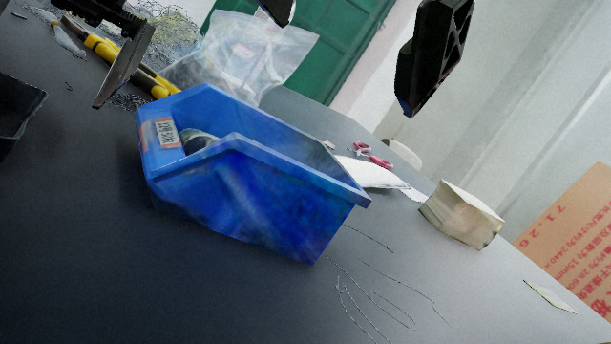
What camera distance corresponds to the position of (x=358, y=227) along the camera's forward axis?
0.677 m

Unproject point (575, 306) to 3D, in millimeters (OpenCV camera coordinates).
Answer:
(513, 255, 1043)

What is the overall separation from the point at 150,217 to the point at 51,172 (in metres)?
0.074

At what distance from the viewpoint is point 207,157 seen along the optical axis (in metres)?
0.407

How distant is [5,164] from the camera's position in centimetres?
35.1

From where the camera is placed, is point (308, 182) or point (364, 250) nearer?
point (308, 182)

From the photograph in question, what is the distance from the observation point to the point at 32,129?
41.5 centimetres

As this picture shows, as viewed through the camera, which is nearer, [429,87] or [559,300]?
[429,87]

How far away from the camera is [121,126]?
20.57 inches

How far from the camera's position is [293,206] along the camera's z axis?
1.490ft

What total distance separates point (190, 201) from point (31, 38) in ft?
1.053

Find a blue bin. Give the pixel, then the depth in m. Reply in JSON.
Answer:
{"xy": [219, 183], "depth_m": 0.421}

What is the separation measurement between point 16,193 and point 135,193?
0.098 m

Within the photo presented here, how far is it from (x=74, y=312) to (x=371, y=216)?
1.747 feet

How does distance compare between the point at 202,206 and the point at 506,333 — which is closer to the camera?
the point at 202,206

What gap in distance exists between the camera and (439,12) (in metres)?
0.189

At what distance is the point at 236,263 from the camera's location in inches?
16.30

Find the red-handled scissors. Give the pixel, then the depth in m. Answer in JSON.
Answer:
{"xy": [372, 158], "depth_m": 1.153}

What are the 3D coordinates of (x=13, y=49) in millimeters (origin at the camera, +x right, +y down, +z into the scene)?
(-286, -120, 538)

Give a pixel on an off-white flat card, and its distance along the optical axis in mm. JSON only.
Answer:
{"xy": [541, 291], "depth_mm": 968}
